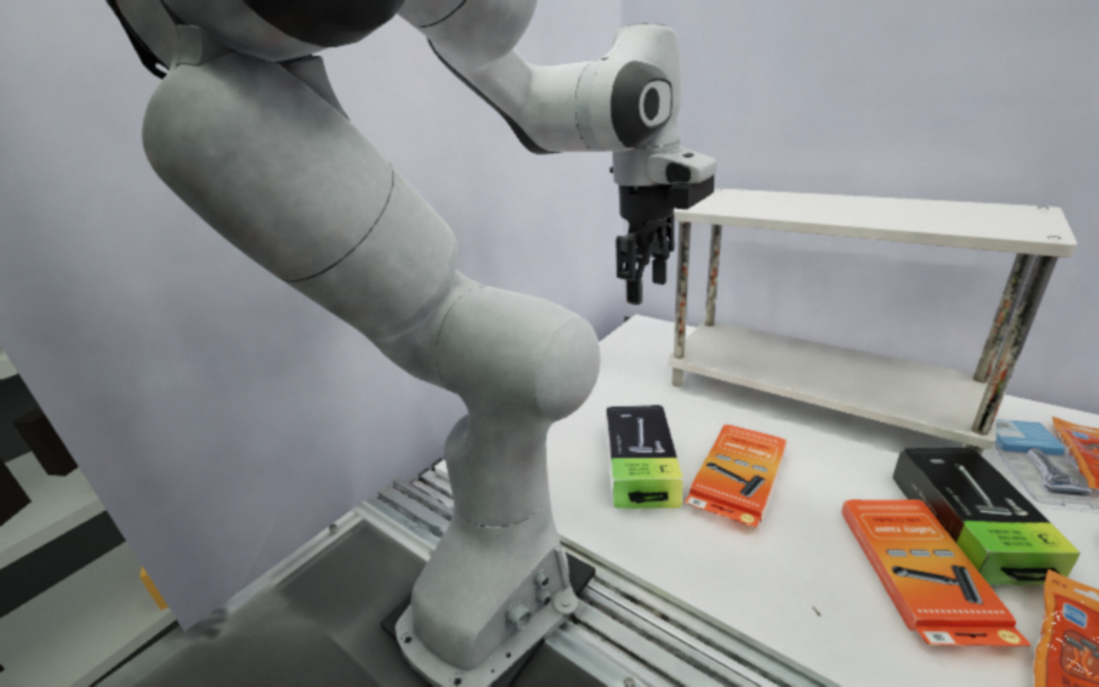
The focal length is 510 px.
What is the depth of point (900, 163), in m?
0.896
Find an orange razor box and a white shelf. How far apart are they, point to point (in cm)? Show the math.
Orange razor box: at (749, 454), depth ≈ 79.6 cm
White shelf: at (719, 344), depth ≈ 103.5 cm
Gap across the image ≈ 17.4 cm
Depth gap = 103.5 - 79.6 = 23.9 cm
Straight-line distance = √(gap across the image² + depth gap²) = √(17.4² + 23.9²) = 29.6 cm
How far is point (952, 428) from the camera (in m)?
0.755
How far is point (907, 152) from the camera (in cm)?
88.4
